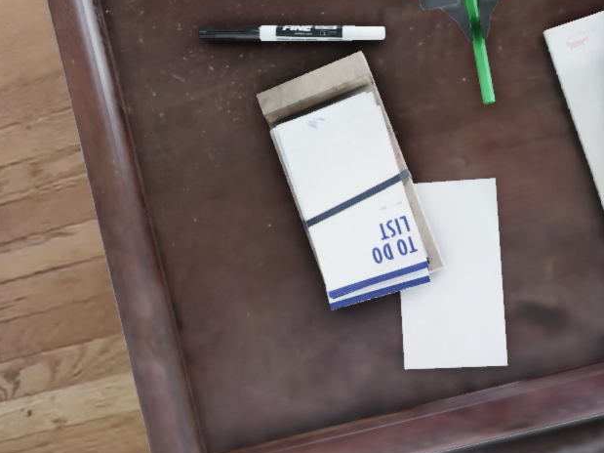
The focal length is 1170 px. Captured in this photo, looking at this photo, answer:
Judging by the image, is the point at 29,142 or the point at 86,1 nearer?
the point at 86,1

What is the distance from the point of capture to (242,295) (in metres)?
0.834

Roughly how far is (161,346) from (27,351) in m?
0.796

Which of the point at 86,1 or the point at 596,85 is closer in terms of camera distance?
the point at 596,85

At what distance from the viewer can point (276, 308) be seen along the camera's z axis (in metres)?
0.828

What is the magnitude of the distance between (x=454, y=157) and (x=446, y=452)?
1.631 feet

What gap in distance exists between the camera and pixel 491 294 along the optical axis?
799mm

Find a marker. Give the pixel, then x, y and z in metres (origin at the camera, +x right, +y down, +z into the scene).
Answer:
[291,34], at (-0.008, -0.137, 0.833)

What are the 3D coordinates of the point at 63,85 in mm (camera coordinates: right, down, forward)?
(-326, -193, 1590)

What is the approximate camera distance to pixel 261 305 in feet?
2.726

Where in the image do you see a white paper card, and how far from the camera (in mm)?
[468, 220], 806 mm

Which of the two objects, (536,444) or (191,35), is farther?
(536,444)

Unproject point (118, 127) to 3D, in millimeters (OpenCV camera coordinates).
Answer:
(-133, -72, 847)

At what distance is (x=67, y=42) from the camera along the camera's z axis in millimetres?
849

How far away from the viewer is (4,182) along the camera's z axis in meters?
1.594

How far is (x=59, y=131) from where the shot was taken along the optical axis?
5.201 feet

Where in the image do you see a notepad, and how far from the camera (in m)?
(333, 124), 0.808 m

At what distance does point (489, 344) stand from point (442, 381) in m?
0.041

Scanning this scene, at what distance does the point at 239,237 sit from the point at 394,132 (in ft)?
0.439

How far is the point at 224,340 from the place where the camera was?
834mm
